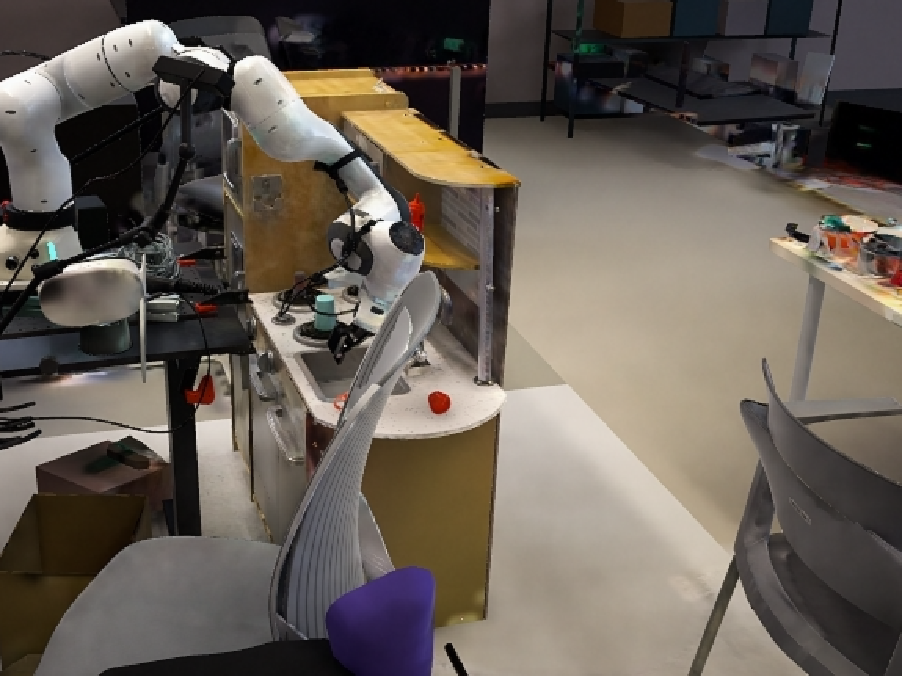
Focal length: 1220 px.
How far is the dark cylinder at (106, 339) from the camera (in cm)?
211.8
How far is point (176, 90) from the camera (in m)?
2.056
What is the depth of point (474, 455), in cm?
246.7
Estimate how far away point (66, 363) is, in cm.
214.6
